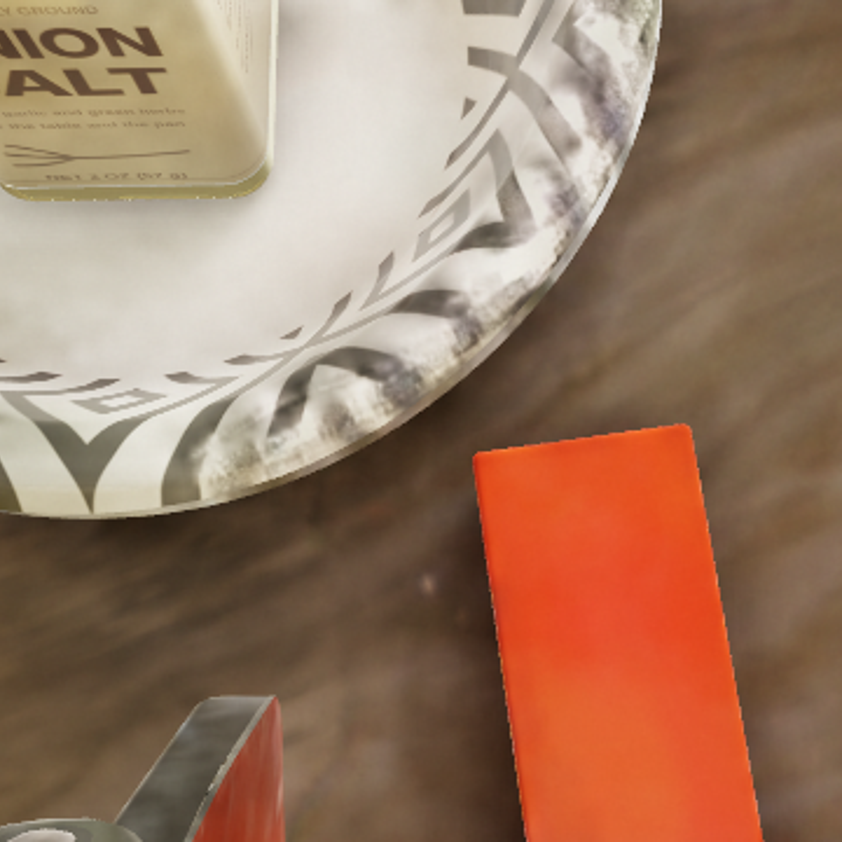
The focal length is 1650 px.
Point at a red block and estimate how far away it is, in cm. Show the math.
Location: (632, 557)
Opposite edges: (500, 664), (726, 631)
Apparent size = √((726 - 500)² + (664 - 631)²) = 228 px
Physical size ≈ 2.9 cm
Distance = focal length × physical size / apparent size = 1650 × 2.9 / 228 = 21.0 cm
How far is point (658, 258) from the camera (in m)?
0.250
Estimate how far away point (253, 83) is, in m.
0.230
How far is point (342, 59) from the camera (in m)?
0.254
